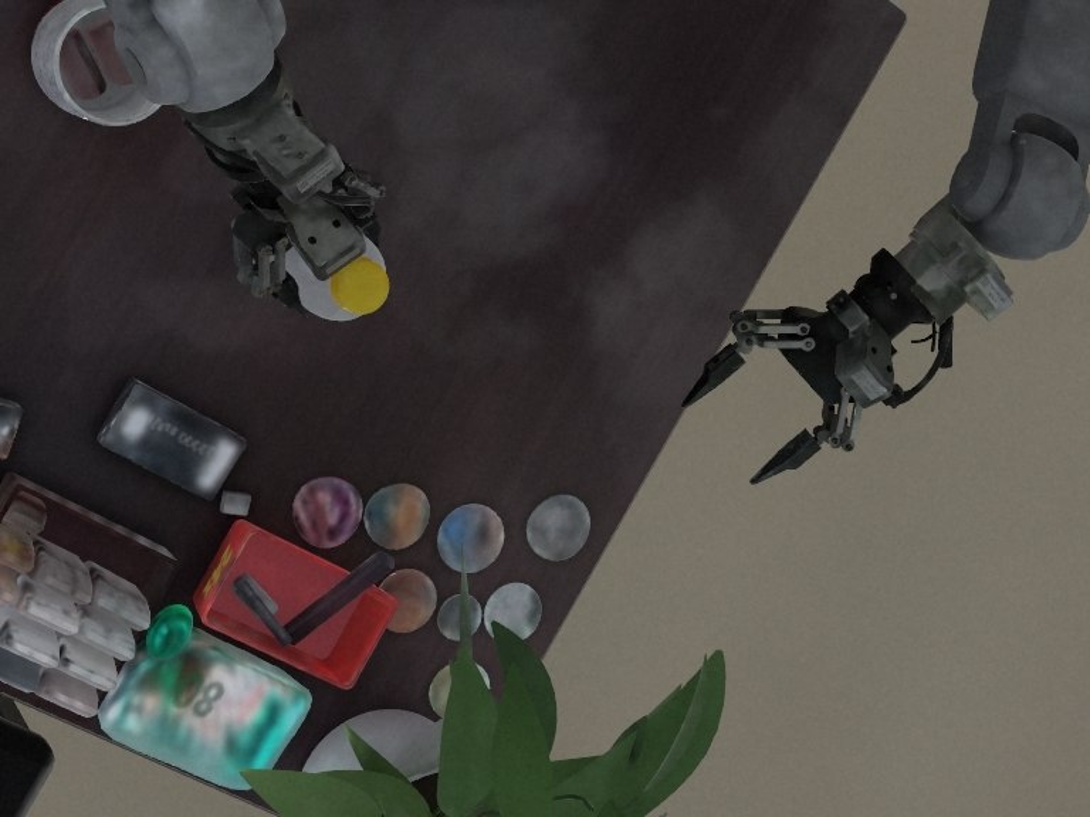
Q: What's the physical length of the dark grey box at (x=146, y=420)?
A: Roughly 0.11 m at its longest.
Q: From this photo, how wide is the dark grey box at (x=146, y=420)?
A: It measures about 0.06 m.
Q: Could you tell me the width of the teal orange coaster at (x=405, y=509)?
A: That'd be about 0.06 m.
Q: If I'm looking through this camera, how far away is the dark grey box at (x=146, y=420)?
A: It's roughly 1.75 m from the lens.
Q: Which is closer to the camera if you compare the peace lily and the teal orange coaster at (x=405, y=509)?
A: Pretty sure it's the peace lily.
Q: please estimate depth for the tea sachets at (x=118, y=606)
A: 1.72 m, roughly.
